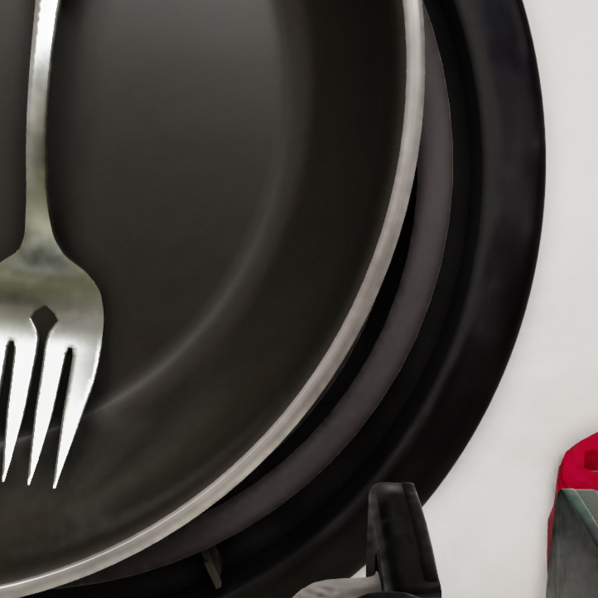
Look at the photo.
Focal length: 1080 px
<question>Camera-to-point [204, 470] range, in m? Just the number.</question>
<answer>0.210</answer>
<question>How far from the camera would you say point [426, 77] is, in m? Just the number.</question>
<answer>0.235</answer>
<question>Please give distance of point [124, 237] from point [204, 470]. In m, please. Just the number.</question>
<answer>0.056</answer>
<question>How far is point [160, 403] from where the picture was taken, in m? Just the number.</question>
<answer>0.235</answer>
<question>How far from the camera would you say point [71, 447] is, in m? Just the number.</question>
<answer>0.237</answer>
